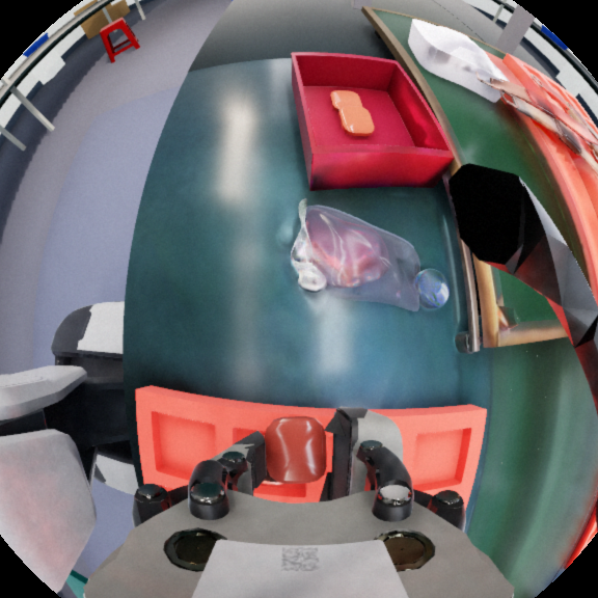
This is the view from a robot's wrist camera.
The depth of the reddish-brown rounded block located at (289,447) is 11.9 cm.
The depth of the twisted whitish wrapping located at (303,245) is 18.9 cm.
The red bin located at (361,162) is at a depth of 17.4 cm.
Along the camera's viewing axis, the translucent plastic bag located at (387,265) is 17.9 cm out.
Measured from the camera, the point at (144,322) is 19.0 cm away.
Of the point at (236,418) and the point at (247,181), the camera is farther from the point at (247,181).
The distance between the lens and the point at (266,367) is 18.4 cm.
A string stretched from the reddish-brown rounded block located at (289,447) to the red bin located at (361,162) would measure 19.6 cm.
